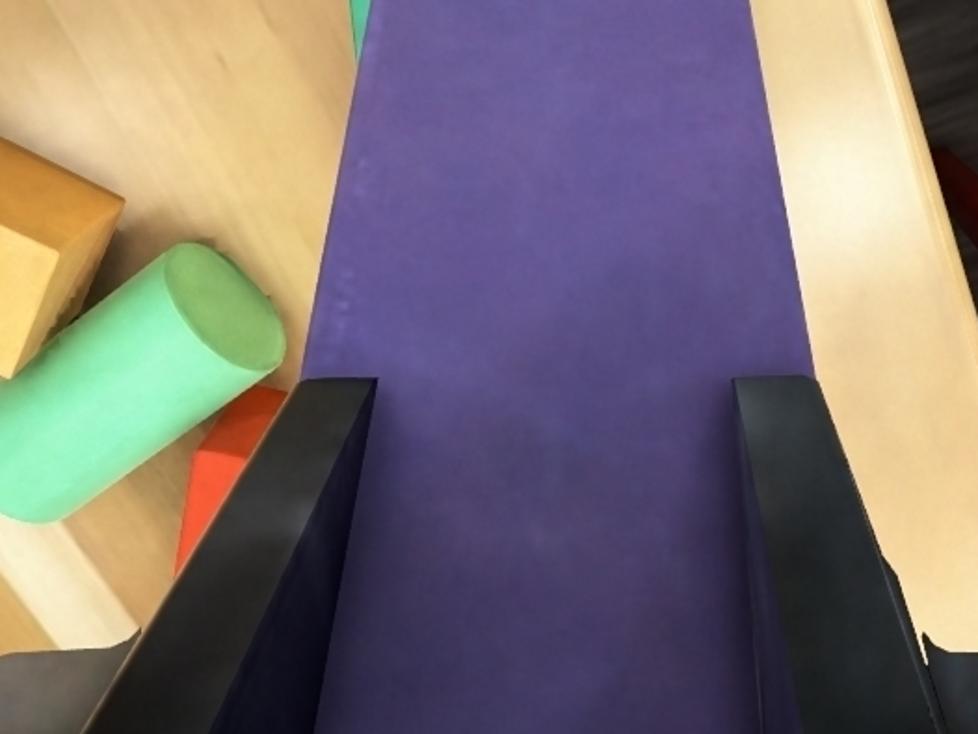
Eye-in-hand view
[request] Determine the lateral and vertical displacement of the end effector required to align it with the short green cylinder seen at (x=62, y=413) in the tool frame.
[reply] Left: 12.9 centimeters / down: 8.3 centimeters
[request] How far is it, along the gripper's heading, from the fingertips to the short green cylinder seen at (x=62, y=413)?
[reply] Approx. 15.8 centimeters
